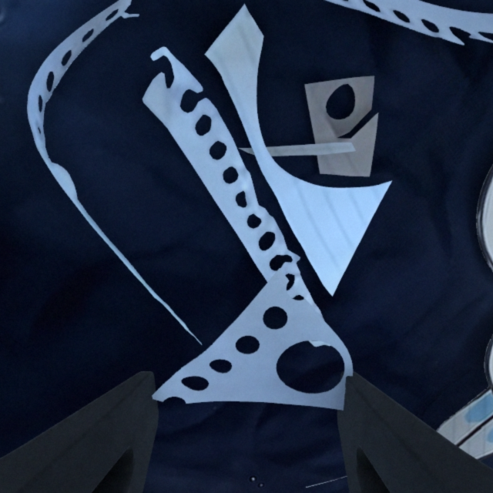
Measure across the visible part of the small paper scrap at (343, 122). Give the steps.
True size ~ 3.2 cm
Opposite edges: (339, 79), (349, 176)
Apparent size = sqrt((349 - 339)**2 + (176 - 79)**2) = 98 px
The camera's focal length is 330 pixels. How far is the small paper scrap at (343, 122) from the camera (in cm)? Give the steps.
Depth = focal length * true size / apparent size = 330 * 3.2 / 98 = 10.8 cm
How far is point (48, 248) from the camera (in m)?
0.118
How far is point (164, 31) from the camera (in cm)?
9.9
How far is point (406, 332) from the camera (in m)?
0.148
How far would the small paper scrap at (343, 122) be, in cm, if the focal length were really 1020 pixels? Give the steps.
Depth = focal length * true size / apparent size = 1020 * 3.2 / 98 = 33.3 cm
